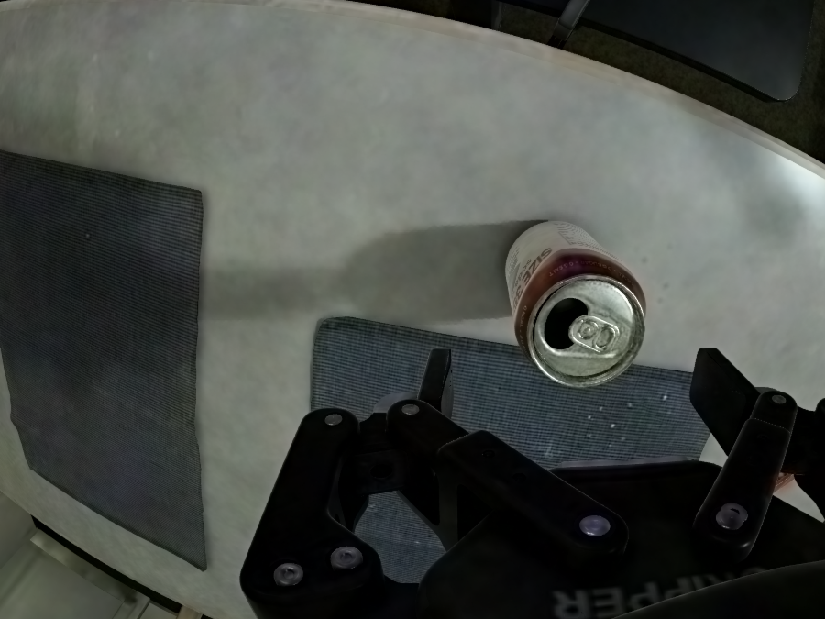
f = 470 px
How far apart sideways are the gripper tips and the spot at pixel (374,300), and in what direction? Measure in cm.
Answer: 11cm left
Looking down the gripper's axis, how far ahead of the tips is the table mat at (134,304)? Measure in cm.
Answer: 15cm
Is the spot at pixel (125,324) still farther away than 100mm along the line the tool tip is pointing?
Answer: yes
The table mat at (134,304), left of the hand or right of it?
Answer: left
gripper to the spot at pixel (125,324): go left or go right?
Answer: left
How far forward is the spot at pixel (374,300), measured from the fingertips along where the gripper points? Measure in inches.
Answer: 6in
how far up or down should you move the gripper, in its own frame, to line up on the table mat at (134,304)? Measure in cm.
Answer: 4cm down
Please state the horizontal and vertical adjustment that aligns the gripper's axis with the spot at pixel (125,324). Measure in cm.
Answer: 36cm left, 6cm down
